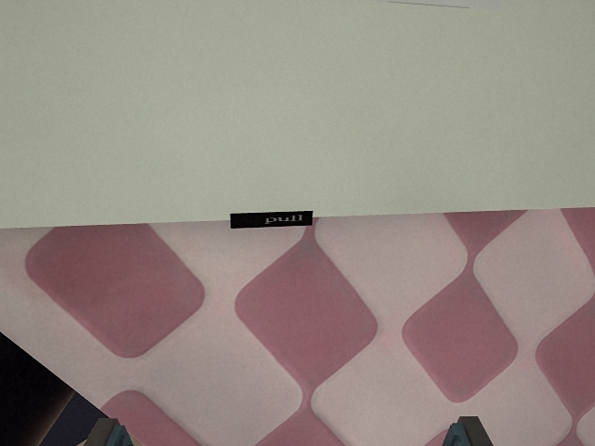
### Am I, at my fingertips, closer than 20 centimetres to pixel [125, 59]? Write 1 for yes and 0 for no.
1

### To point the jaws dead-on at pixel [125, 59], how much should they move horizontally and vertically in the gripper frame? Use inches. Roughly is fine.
left 2 inches; up 4 inches

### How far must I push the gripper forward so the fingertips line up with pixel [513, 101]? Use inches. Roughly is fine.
4 inches

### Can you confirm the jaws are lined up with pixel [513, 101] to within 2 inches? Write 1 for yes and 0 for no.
0

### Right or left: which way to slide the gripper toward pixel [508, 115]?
right

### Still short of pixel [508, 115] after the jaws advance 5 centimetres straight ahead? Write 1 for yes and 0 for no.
1

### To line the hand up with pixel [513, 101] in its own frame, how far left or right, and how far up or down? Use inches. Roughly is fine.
right 4 inches; up 3 inches

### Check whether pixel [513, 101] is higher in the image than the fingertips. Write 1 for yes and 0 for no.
1

